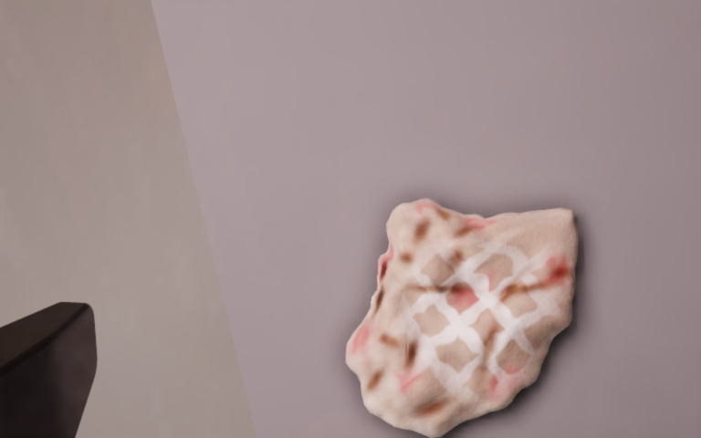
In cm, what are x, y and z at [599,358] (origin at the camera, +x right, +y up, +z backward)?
(11.3, -6.3, -36.7)

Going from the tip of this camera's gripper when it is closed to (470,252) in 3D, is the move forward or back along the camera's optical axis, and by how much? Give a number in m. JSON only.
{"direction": "forward", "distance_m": 0.236}

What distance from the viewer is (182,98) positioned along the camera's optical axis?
39.8 centimetres

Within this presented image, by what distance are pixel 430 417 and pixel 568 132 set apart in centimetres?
14.6

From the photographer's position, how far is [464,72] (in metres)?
0.385

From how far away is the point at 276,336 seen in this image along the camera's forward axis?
383 millimetres

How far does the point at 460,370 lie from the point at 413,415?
0.029m

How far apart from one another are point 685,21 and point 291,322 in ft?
0.761

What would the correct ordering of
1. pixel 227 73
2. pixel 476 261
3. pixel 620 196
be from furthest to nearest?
pixel 227 73
pixel 620 196
pixel 476 261

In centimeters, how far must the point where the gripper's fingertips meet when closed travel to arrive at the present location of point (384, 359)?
24.3

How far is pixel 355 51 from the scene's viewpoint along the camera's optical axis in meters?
0.391

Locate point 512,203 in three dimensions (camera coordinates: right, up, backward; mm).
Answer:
(76, 7, -377)

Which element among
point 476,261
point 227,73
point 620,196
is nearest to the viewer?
point 476,261

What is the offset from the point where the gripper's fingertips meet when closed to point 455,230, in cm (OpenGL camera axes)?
(3.7, 1.3, -24.4)

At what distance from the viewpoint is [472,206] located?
1.243 feet

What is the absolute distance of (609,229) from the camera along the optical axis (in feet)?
1.219

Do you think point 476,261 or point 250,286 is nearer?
point 476,261

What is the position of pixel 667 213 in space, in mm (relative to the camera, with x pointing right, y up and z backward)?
(145, 2, -369)

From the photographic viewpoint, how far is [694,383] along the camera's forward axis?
36.2 centimetres

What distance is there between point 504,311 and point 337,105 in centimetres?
12.7

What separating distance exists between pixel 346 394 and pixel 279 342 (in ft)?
0.130

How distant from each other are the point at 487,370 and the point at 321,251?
0.312 ft

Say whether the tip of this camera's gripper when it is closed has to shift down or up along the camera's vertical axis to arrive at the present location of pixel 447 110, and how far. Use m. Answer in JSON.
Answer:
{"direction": "up", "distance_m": 0.070}

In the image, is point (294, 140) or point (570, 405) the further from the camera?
point (294, 140)

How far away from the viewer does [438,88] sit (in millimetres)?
386

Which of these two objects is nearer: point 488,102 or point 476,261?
point 476,261

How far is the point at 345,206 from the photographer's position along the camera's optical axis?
38.5 cm
